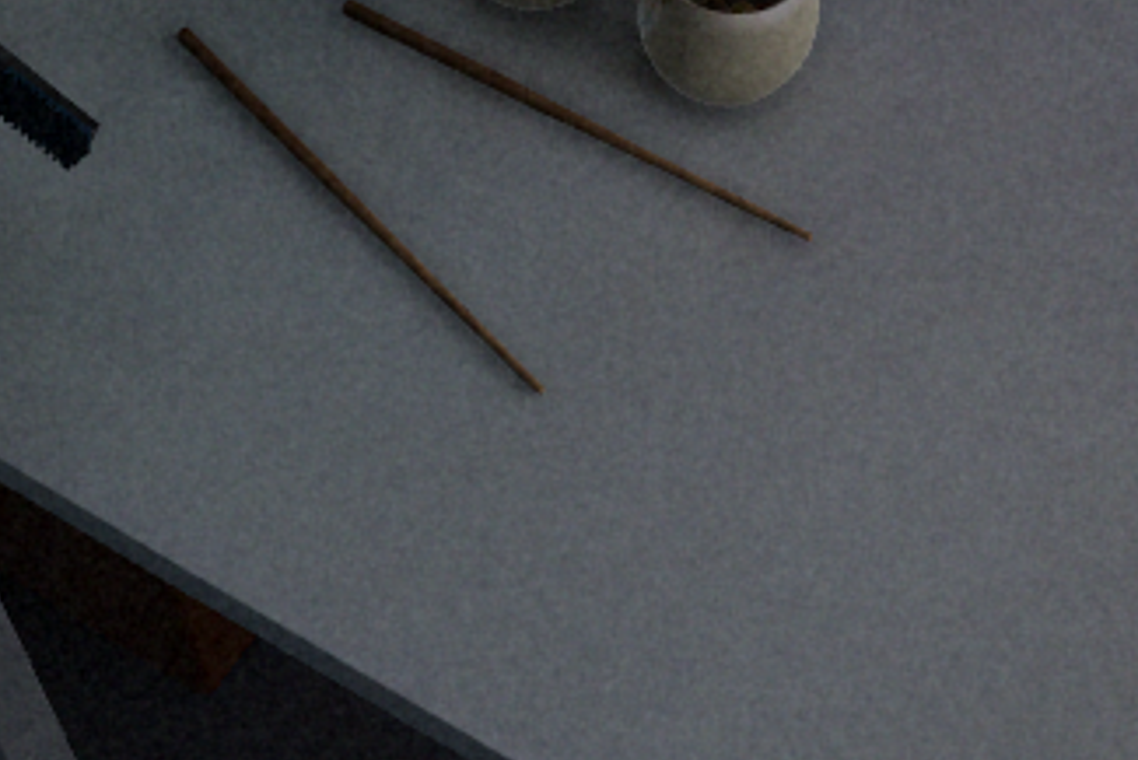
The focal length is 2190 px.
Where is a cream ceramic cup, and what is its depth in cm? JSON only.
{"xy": [754, 64], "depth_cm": 92.7}
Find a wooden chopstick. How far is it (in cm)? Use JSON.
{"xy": [267, 120], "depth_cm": 96.3}
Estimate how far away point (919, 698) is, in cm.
81.8
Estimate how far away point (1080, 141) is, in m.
0.946
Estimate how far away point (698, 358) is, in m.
0.898
